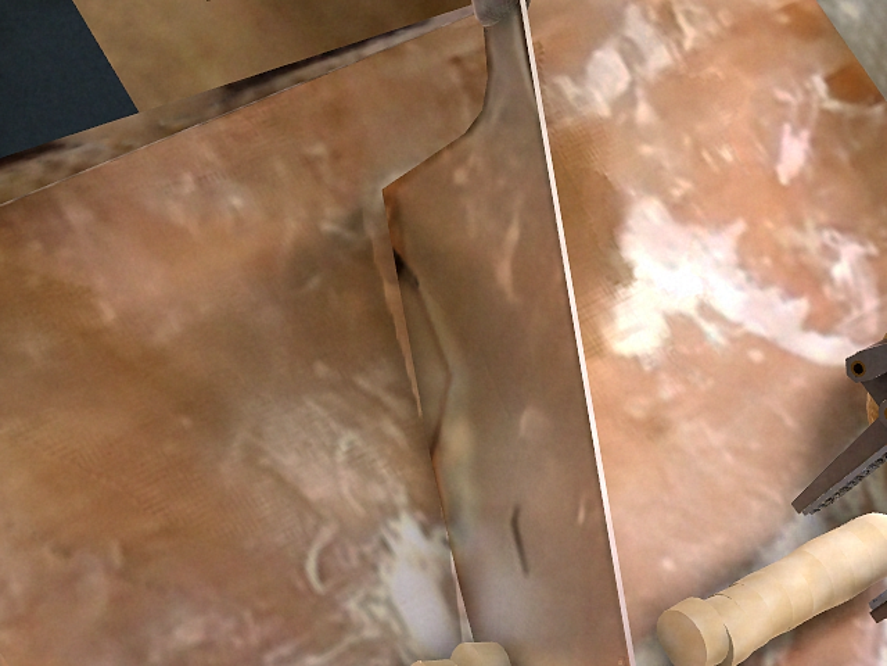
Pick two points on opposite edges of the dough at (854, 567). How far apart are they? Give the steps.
True span: about 2.4 cm
Edges: (834, 530), (866, 588)
Apparent span = sqrt((866 - 834)^2 + (588 - 530)^2) = 66 px
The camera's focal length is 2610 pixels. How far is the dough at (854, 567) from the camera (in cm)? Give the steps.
Distance from the camera = focal length * true span / apparent span = 2610 * 2.4 / 66 = 94.9 cm
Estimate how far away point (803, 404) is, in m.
1.021
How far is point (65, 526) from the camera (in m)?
0.854
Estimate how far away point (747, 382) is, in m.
1.013
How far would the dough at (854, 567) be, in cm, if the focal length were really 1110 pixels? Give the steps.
Distance from the camera = focal length * true span / apparent span = 1110 * 2.4 / 66 = 40.4 cm
